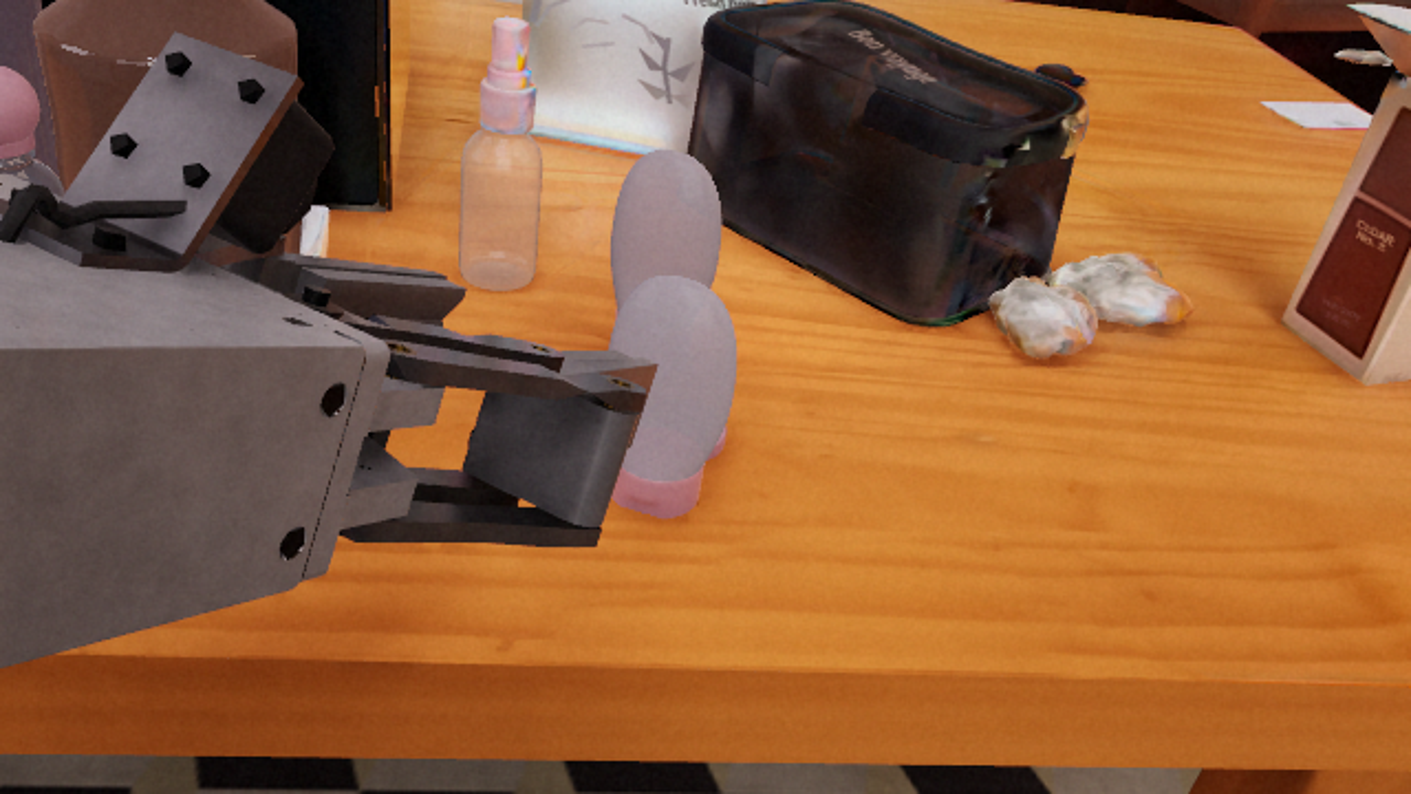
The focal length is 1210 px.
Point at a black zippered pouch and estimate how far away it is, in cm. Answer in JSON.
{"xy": [869, 129], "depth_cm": 51.6}
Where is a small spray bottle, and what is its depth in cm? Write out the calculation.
Position in the image: (512, 190)
Edges: (461, 207), (540, 210)
Span in pixels = √((540 - 461)² + (210 - 207)²) = 79 px
Real span ≈ 3.2 cm
Distance from the camera = focal length · real span / span in pixels = 1210 · 3.2 / 79 = 49.0 cm
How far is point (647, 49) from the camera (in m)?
0.621
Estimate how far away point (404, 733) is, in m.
0.349
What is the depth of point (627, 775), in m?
1.230
